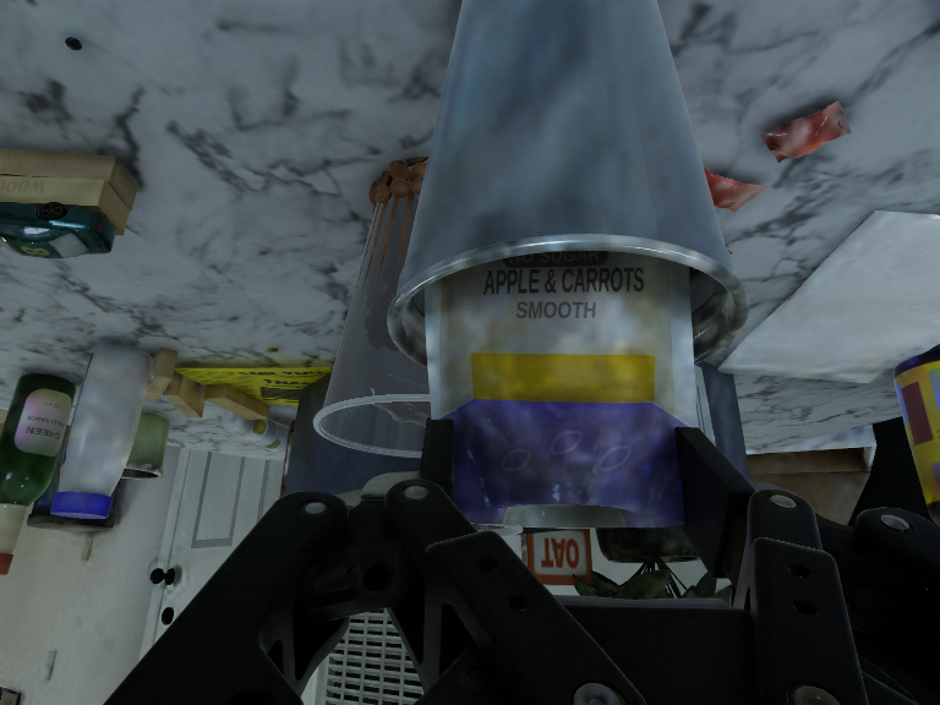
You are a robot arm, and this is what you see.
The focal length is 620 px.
how far forward must the claw go to be level with the white bottle at pixel (125, 381)
323mm

For alignment with the white bottle at pixel (125, 381), what lateral step should the arm take?
293mm left

Work out where to send the fingers, relative to themselves, to reach the toy car at pixel (25, 235).
217mm left, 44mm up, 127mm forward

Give the horizontal offset in the image from the fingertips to the white paper at pixel (865, 331).
273mm right

quick check: the light wooden block at pixel (94, 193) left or right of the tool tip
Left

In the gripper's own frame, what's the up/down move from the current aim to the light wooden block at pixel (94, 193)?
61mm up

In the direction the gripper is pointing, how far off is the white paper at pixel (865, 331)?
276mm

Suppose you drive the end effector forward by 280mm. Would you still come up short of the light wooden block at pixel (94, 193)? Yes or no?
No

